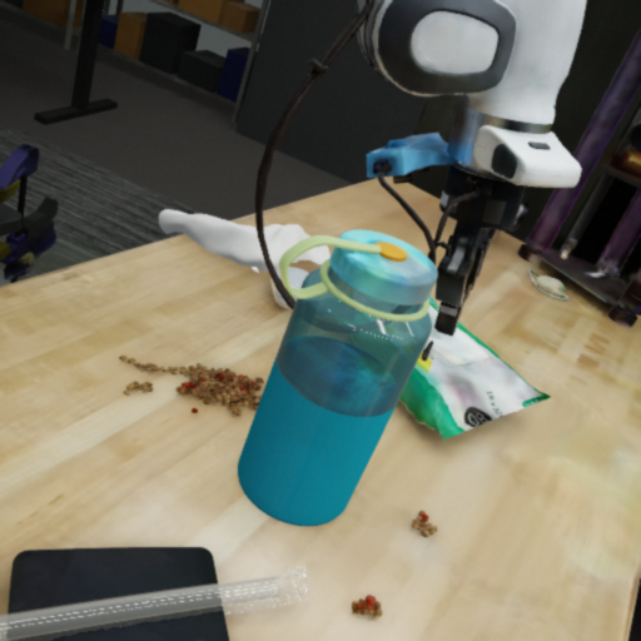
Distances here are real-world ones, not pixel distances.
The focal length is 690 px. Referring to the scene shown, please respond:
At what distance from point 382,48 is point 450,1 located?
63 mm

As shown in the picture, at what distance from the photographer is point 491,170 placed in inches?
23.59

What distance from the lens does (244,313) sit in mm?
733

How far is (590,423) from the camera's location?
77.5 centimetres

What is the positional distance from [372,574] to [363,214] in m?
0.708

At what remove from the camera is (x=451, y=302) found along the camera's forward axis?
0.682 meters

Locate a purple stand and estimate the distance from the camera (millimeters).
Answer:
[596, 142], 1065 millimeters

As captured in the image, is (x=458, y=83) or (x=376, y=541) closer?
(x=376, y=541)

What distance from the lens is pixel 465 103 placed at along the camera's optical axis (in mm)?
615

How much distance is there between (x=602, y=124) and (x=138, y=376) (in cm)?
82.6

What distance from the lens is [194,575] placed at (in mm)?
422

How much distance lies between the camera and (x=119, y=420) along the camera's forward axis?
539 millimetres

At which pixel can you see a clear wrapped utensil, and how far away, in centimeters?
(289,585), 43.3 centimeters

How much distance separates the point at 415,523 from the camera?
0.538 meters

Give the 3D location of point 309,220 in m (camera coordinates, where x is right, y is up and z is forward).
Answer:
(-0.016, 0.146, 1.010)

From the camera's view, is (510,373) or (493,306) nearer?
(510,373)

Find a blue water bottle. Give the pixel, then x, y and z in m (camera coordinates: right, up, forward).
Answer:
(328, 393), at (0.005, -0.047, 0.441)

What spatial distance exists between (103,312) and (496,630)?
434 millimetres

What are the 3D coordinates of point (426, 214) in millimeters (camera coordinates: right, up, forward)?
(186, 186, 1208)

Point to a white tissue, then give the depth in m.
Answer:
(217, 242), 0.802 m

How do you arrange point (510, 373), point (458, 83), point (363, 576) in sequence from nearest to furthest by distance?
point (363, 576)
point (458, 83)
point (510, 373)
